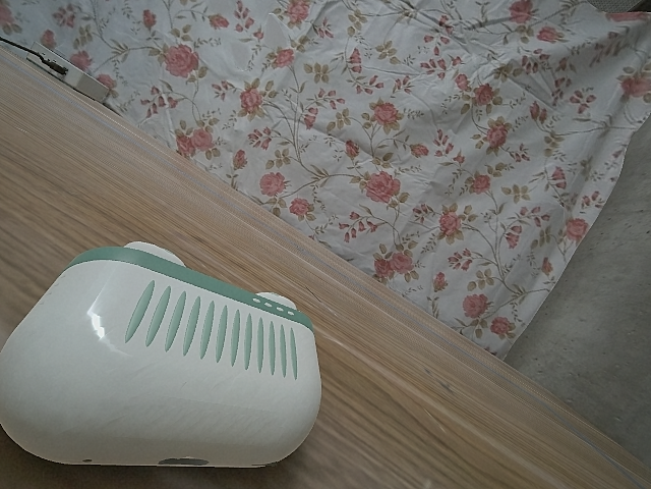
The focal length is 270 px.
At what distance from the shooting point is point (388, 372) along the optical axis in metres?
0.158

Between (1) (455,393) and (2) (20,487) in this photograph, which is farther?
(1) (455,393)

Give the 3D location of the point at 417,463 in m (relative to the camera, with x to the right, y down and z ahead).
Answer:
(0.032, 0.077, 0.095)

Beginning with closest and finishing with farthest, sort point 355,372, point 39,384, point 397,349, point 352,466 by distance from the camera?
point 39,384 < point 352,466 < point 355,372 < point 397,349

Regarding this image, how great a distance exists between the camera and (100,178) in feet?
0.572

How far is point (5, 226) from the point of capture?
0.084m

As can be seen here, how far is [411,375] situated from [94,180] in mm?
232

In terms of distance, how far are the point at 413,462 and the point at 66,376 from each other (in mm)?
105

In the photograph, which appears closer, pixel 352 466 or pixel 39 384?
pixel 39 384

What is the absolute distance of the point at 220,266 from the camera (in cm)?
15.7

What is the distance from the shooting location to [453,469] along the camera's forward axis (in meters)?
0.105

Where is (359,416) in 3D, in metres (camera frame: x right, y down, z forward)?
(0.013, 0.064, 0.101)

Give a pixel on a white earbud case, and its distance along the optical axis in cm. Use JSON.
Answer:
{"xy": [142, 336], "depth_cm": 4.4}

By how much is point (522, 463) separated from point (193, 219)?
0.263 metres

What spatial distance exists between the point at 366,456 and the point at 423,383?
0.355 feet

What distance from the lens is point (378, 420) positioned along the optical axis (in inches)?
4.18

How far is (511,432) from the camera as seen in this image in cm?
18.8

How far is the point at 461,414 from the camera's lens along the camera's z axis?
0.540 ft
